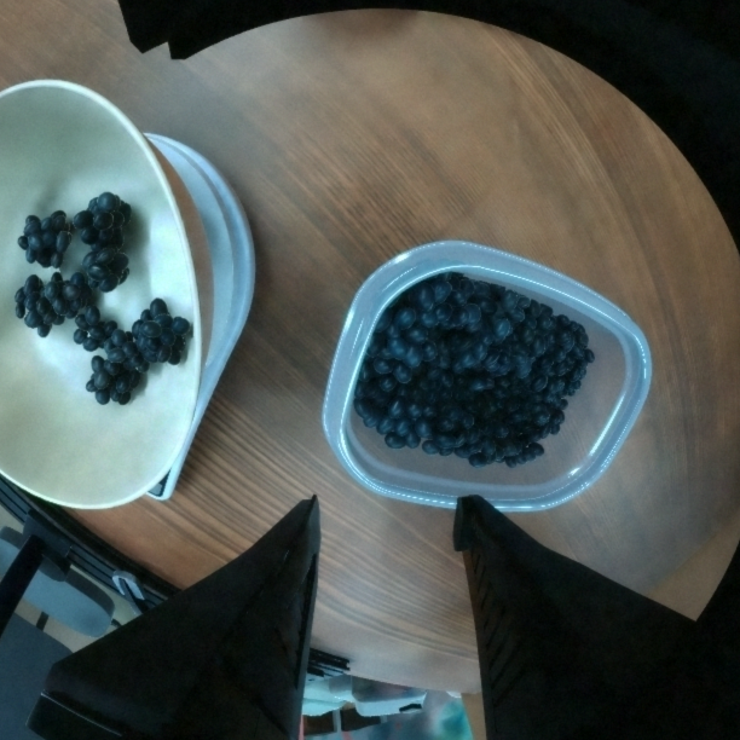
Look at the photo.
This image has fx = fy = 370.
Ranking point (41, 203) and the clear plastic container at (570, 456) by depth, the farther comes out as the clear plastic container at (570, 456).
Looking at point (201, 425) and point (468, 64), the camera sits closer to point (468, 64).
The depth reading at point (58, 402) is 0.150 m.
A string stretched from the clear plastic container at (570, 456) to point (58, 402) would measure 0.294 m.
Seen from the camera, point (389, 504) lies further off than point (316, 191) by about 0.090 m.
